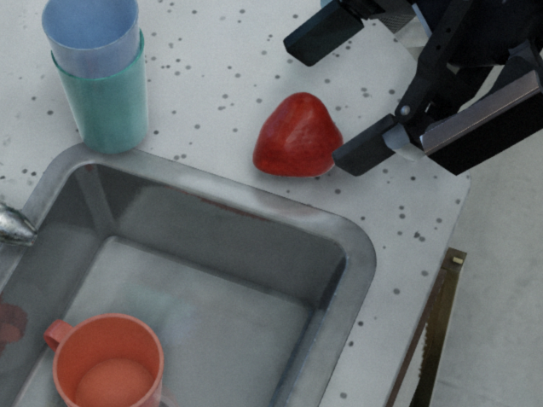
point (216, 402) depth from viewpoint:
24 inches.
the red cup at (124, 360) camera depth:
24 inches.
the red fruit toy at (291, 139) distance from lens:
23 inches.
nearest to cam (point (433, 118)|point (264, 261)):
Point (433, 118).
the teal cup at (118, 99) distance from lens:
23 inches.
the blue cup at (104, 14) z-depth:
23 inches.
